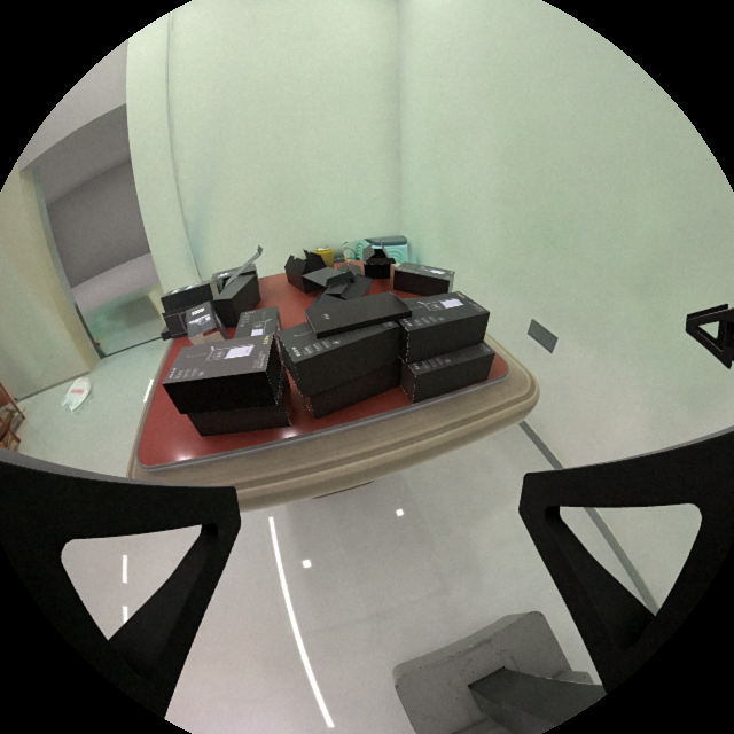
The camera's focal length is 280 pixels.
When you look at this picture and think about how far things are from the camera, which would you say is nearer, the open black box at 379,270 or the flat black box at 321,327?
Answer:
flat black box
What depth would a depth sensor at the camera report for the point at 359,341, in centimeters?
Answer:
42.1
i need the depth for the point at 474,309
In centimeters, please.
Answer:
49.1
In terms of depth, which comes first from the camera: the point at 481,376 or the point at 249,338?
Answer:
point at 249,338
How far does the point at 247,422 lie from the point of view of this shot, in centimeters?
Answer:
44.3
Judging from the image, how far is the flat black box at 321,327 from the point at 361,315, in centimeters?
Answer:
7.0
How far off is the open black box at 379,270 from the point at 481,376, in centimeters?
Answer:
57.9
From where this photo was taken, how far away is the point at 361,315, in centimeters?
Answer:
45.0
